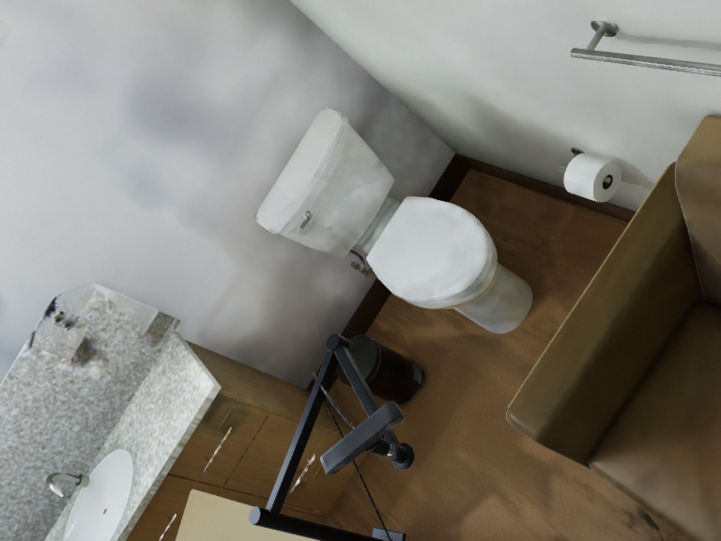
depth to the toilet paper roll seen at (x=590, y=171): 1.86 metres.
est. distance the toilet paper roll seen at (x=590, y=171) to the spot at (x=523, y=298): 0.71 metres.
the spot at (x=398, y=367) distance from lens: 2.57 metres.
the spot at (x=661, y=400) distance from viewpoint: 1.57 metres.
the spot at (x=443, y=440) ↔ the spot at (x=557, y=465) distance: 0.45 metres.
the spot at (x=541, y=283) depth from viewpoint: 2.48 metres.
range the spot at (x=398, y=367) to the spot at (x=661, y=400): 1.14 metres.
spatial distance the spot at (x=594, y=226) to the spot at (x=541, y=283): 0.27 metres.
